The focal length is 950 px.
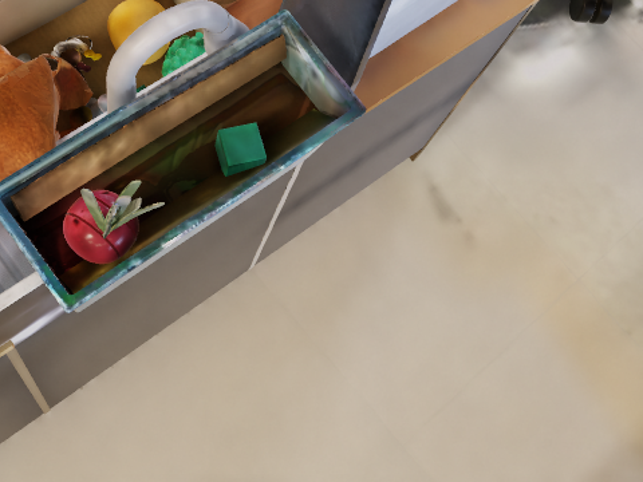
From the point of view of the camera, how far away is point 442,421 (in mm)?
1416

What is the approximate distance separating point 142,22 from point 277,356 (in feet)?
2.050

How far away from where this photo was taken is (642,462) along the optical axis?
145.8 cm

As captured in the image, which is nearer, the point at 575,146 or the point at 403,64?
the point at 403,64

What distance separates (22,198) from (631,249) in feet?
3.807

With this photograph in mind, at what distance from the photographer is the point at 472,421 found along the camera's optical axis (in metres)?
1.425

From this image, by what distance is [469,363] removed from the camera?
4.758 feet

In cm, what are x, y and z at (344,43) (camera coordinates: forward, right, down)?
(74.2, 1.8, -15.4)

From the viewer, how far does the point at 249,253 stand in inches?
49.33

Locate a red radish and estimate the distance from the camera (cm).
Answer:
[89,230], 63.9 cm

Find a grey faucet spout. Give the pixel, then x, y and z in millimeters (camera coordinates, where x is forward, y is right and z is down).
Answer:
[220, 20], at (674, -72, -156)

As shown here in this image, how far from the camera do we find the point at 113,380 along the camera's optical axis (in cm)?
134.0

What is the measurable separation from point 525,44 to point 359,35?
993 millimetres

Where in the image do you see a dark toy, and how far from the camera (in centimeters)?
[74, 44], 91.8 centimeters

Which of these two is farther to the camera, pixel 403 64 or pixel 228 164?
pixel 403 64

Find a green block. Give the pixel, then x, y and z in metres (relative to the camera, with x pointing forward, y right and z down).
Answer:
(243,147), at (0.691, -0.057, -0.068)

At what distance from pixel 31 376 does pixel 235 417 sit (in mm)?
418

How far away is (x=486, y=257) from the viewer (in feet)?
4.945

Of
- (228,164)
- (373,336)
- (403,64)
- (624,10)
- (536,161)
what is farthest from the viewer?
(624,10)

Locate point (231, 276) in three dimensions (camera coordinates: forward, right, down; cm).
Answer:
(131.1, -12.5, 4.9)

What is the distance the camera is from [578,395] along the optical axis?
1469mm
